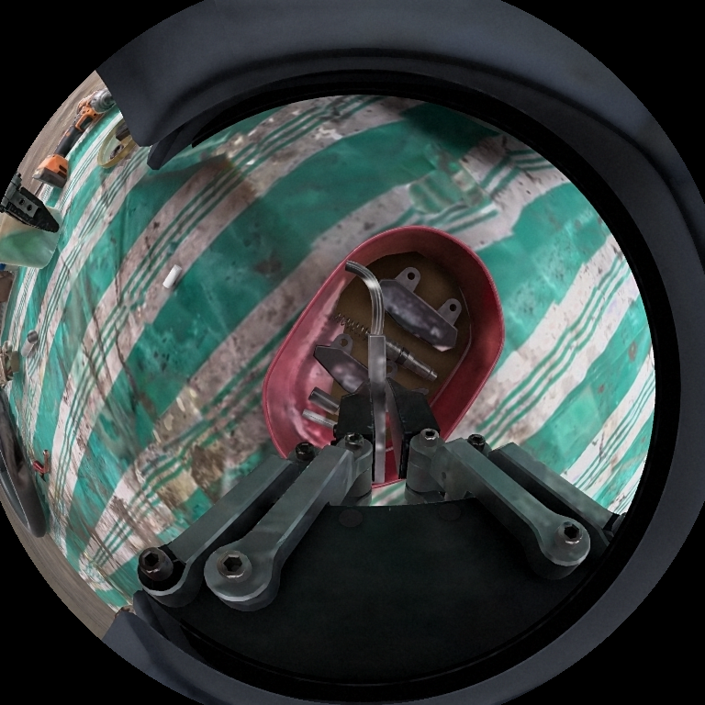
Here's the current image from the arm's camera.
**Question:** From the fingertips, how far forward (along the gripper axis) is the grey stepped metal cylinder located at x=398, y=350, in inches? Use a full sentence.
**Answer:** The gripper's remaining advance to be level with the grey stepped metal cylinder located at x=398, y=350 is 2 inches.

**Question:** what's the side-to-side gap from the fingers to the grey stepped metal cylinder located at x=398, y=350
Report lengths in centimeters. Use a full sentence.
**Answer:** The lateral shift required before the jaws line up with the grey stepped metal cylinder located at x=398, y=350 is 2 centimeters right.

